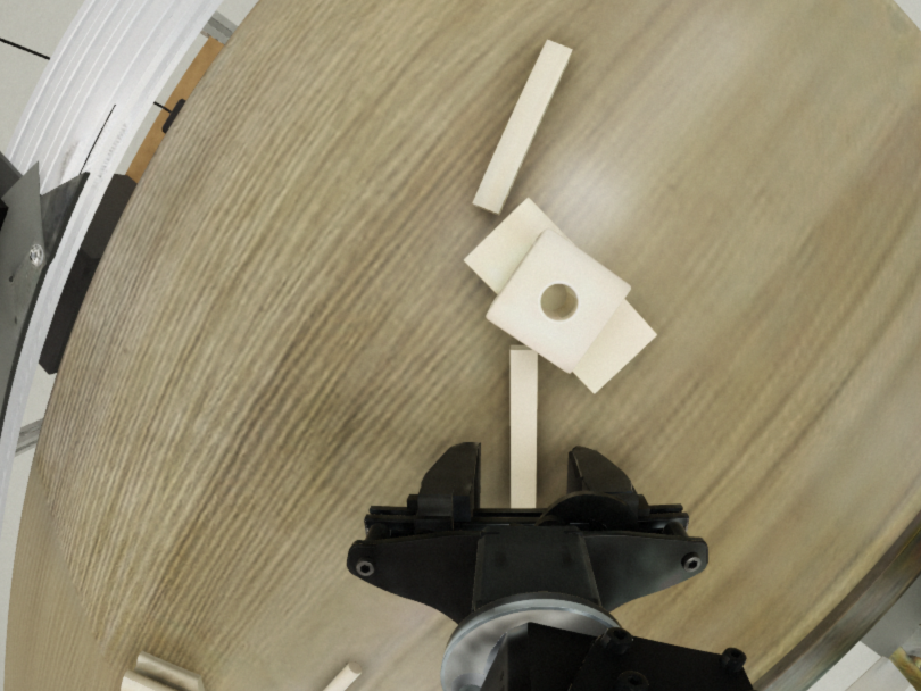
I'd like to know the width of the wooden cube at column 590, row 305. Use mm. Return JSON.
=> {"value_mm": 29}
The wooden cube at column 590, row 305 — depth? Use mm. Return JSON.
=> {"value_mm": 144}
